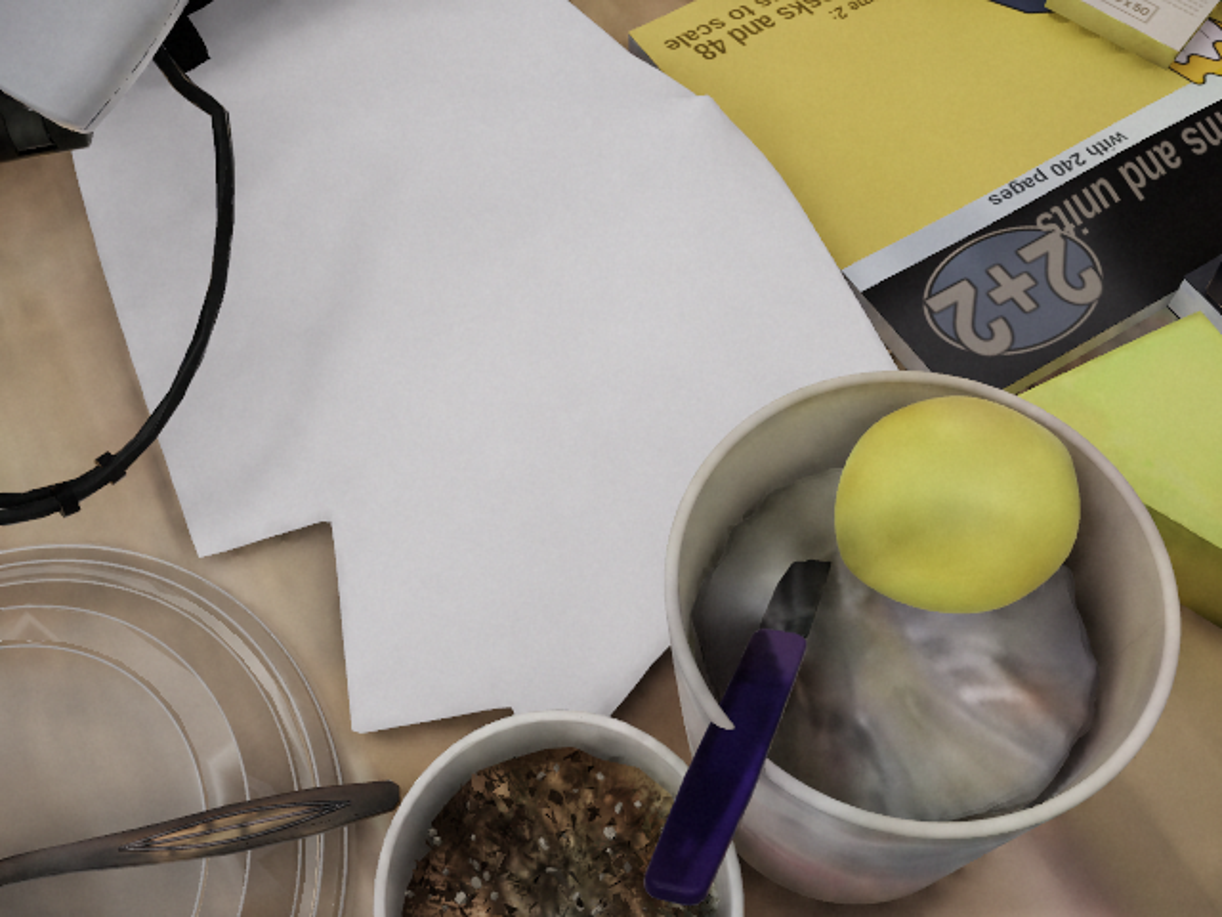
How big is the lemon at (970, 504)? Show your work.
True size ≈ 4.7 cm
Endpoints: (834, 504), (1080, 504)
Size in the image = 1080 - 834 = 246 px
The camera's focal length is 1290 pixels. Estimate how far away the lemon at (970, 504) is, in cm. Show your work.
Distance from the camera = focal length * true size / size in the image = 1290 * 4.7 / 246 = 24.6 cm
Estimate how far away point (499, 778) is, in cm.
31.1
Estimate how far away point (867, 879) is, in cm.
28.3
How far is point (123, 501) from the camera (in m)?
0.397
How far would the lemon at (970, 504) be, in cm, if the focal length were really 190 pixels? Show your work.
Distance from the camera = focal length * true size / size in the image = 190 * 4.7 / 246 = 3.6 cm
